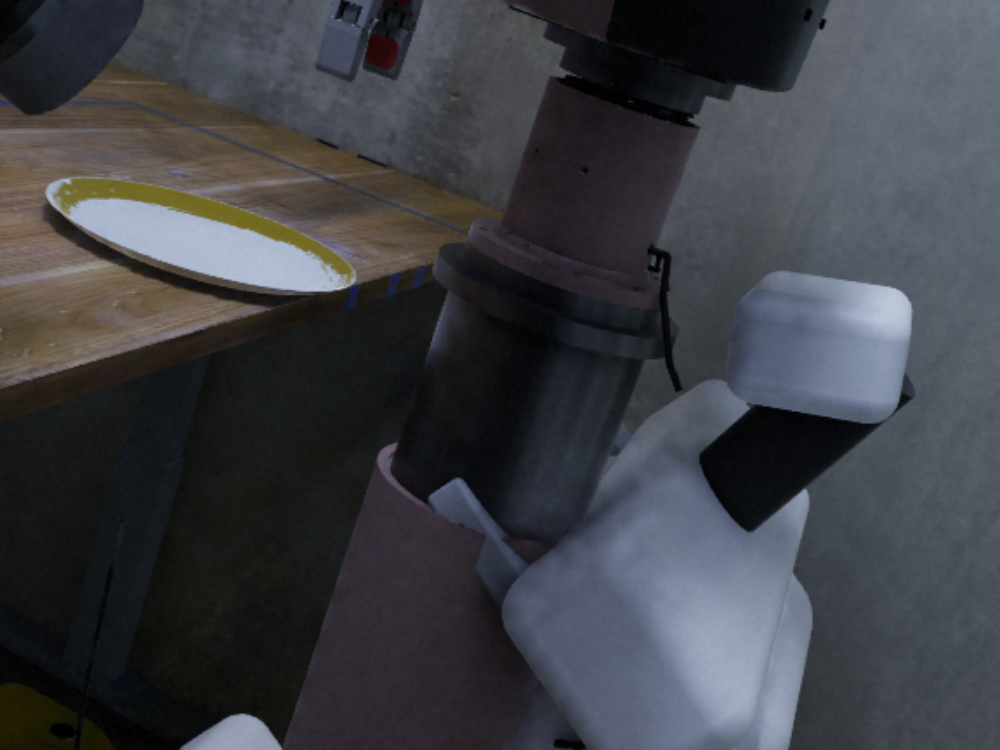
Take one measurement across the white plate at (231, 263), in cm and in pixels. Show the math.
Physical size ≈ 25.9 cm
Edges: (45, 194), (354, 282)
Apparent size = √((354 − 45)² + (282 − 194)²) = 321 px
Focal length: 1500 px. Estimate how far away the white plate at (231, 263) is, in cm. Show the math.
Distance = focal length × physical size ÷ apparent size = 1500 × 25.9 ÷ 321 = 121.0 cm
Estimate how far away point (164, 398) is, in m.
2.04
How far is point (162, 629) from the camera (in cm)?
218.4
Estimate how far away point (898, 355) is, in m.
0.99
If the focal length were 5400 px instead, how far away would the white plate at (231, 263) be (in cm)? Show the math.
Distance = focal length × physical size ÷ apparent size = 5400 × 25.9 ÷ 321 = 435.7 cm
